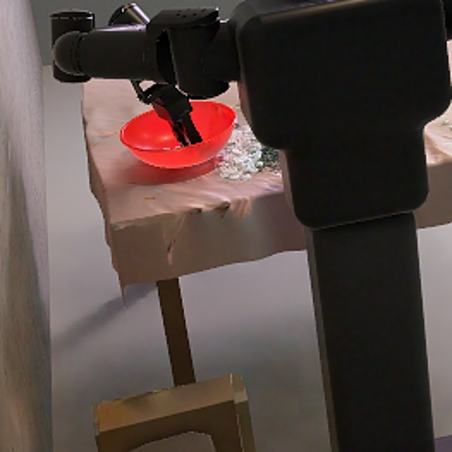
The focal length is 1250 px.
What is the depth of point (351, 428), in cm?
224.7
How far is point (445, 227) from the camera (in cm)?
377.4
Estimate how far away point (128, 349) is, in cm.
340.8
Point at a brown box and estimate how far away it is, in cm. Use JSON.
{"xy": [176, 408], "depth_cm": 244.1}
